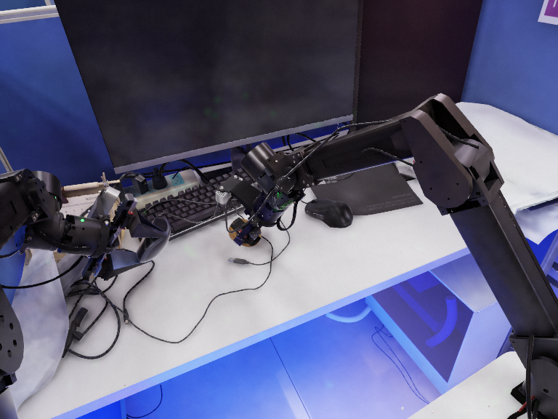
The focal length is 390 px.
I'm curious how long the black mouse @ (333, 217) is. Give it in cm. Number only.
11.5
How far would I have to move to get from the black mouse @ (333, 217) to the thin dark grey cable @ (243, 262) in a straight line, in cm? Number only.
22.7
